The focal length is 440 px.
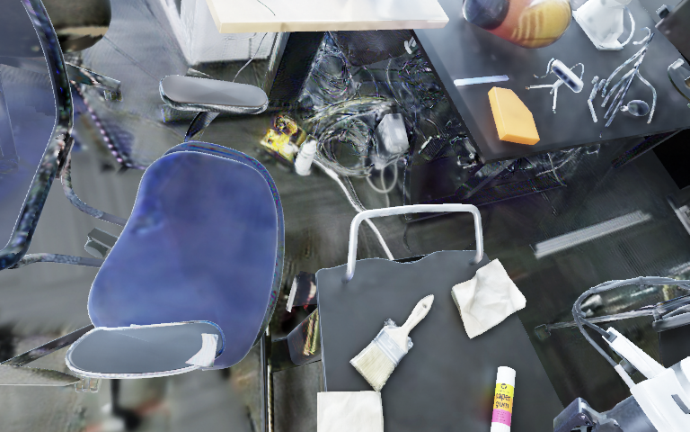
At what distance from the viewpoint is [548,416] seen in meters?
0.814

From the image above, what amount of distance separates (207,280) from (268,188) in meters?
0.264

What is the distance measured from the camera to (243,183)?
1.025 meters

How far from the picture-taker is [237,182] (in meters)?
1.021

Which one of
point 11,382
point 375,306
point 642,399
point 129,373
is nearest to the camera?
point 642,399

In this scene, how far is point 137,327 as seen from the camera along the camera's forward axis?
712mm

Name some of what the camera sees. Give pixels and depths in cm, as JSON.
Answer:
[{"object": "paint brush", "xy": [394, 340], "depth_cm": 75.7}, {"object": "glue stick", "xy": [503, 417], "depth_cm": 74.8}, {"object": "wrinkled beige sheet", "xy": [488, 300], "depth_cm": 87.2}, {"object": "office chair", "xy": [213, 278], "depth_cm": 90.6}]

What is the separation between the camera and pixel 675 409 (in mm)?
471

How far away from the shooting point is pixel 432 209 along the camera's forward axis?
81.5 cm

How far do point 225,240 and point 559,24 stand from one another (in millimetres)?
1337

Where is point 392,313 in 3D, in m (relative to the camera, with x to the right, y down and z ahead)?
(0.085, 0.176, 0.792)

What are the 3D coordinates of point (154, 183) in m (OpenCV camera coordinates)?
(-0.412, -0.071, 0.952)

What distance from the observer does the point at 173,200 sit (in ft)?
3.132

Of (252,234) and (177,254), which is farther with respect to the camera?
(252,234)

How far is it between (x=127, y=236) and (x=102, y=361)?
0.947 ft

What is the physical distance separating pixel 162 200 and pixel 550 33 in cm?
137.9

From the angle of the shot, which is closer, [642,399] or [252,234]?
[642,399]

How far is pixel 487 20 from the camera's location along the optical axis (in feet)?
5.016
